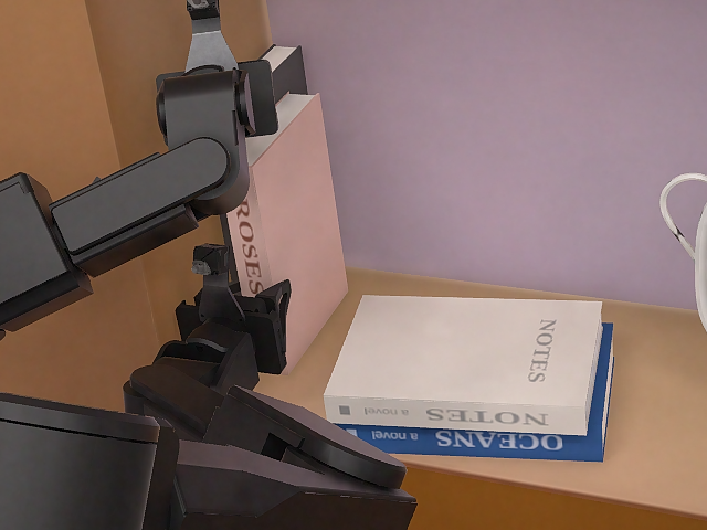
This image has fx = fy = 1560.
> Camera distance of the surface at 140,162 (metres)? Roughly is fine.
1.3 m
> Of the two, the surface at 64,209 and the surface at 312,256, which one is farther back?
the surface at 312,256
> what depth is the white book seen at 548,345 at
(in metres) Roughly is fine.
1.4 m
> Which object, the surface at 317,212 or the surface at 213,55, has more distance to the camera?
the surface at 317,212
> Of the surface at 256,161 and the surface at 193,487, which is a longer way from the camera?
the surface at 256,161
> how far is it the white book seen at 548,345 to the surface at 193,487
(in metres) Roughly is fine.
0.6 m
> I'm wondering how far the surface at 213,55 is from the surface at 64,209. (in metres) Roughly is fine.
0.2 m
